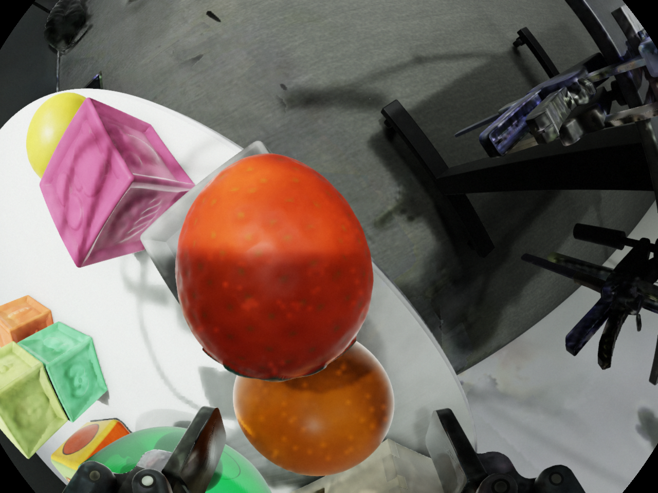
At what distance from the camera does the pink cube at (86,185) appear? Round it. About 3 inches.
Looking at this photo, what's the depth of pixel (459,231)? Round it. About 35 inches.
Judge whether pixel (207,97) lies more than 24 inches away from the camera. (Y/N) Y.
